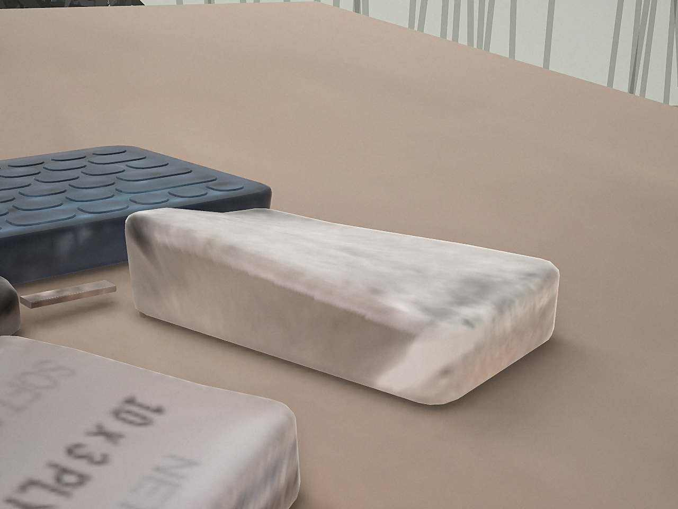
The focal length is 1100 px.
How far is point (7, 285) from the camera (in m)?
0.294
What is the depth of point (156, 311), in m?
0.301
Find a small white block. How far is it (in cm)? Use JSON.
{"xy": [318, 309], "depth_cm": 26.3}
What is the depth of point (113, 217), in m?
0.346
